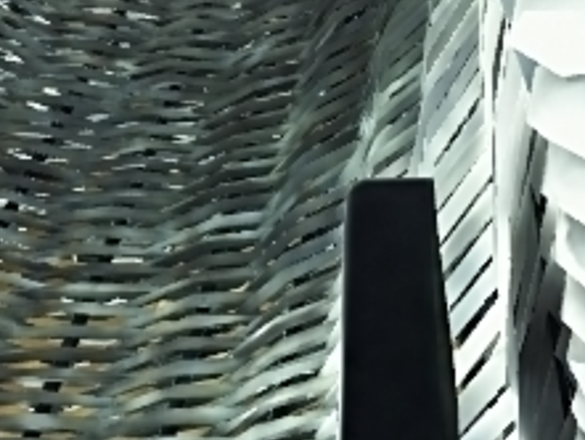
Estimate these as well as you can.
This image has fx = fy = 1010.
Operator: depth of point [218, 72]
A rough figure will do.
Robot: about 0.28m
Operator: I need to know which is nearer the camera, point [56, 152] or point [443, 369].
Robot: point [443, 369]
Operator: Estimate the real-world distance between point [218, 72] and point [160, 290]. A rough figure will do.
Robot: about 0.08m
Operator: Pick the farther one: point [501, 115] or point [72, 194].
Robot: point [72, 194]
